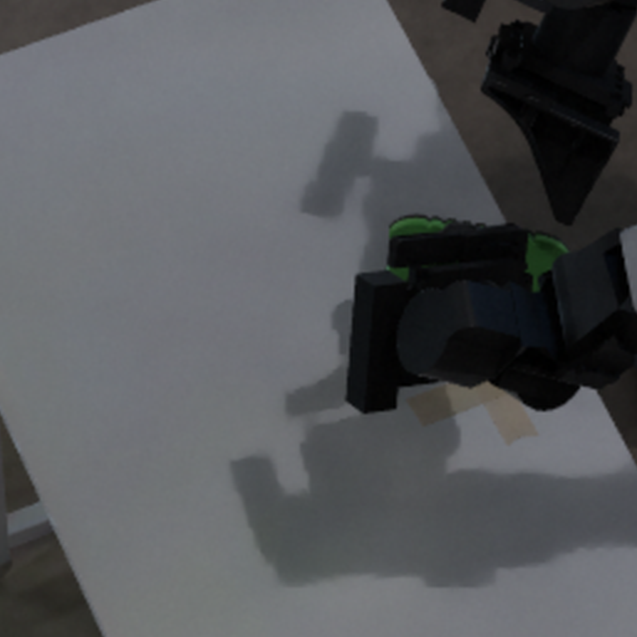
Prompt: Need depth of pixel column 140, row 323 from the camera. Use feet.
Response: 11.2

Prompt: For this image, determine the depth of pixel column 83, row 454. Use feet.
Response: 11.0

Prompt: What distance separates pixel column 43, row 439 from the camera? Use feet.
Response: 11.0

